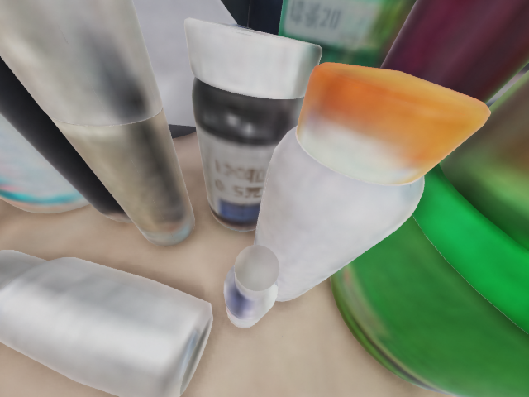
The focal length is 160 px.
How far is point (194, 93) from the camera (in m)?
0.068
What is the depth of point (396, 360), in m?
0.072
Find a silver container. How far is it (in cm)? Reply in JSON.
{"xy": [43, 308], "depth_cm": 5.7}
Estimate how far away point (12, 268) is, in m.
0.069
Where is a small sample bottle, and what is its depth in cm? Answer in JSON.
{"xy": [247, 284], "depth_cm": 4.4}
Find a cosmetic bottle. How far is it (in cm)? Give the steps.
Pixel: (147, 151)
Edge pixels: (105, 186), (171, 134)
Span in pixels = √((171 - 105)² + (186 - 134)²) = 84 px
Real span ≈ 3.5 cm
Depth = focal length · real span / span in pixels = 160 · 3.5 / 84 = 6.7 cm
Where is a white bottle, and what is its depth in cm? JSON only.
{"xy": [311, 203], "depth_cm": 3.5}
